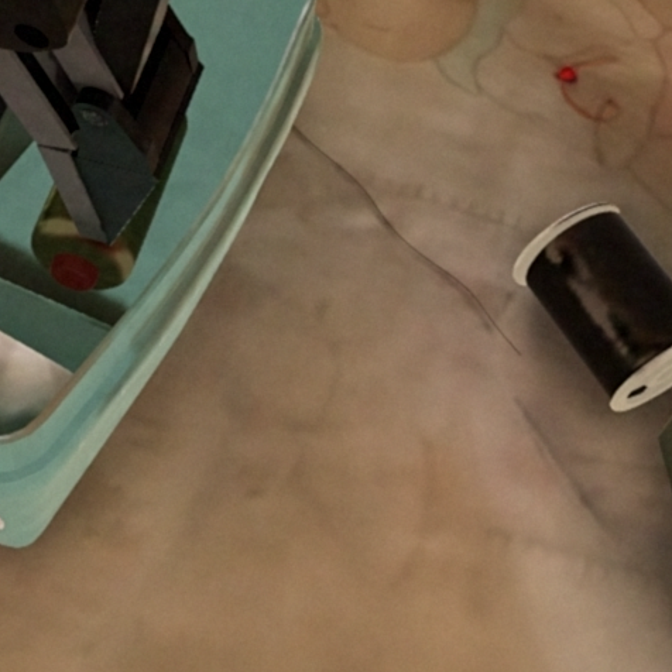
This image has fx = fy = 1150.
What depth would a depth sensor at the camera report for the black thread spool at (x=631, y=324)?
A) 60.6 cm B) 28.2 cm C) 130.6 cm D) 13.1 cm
B)
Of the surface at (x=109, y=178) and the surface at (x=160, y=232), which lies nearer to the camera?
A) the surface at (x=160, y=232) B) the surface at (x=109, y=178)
B)
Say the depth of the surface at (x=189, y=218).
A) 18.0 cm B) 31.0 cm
B)
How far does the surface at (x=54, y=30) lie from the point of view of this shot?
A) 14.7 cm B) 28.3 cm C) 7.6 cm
A)
